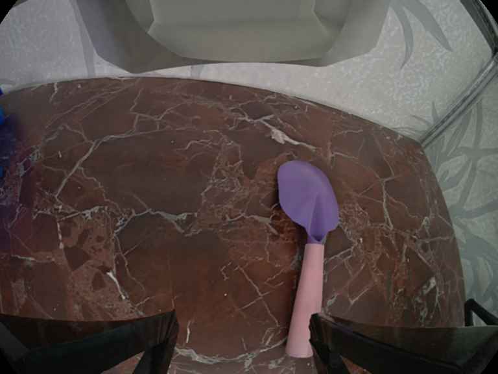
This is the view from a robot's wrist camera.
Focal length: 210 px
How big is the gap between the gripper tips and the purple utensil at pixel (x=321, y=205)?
Around 141 millimetres
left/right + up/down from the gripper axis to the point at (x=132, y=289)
93 millimetres left / 18 millimetres down
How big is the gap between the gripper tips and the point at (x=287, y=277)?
Around 108 millimetres
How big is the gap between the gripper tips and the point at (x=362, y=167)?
Around 282 millimetres
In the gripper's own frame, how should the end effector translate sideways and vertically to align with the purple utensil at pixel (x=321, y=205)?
72 millimetres right / 52 millimetres up
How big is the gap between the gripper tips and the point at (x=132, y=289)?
Around 113 millimetres
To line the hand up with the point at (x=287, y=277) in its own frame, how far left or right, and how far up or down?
38 millimetres right / 14 millimetres down
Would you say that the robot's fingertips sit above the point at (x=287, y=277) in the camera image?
No
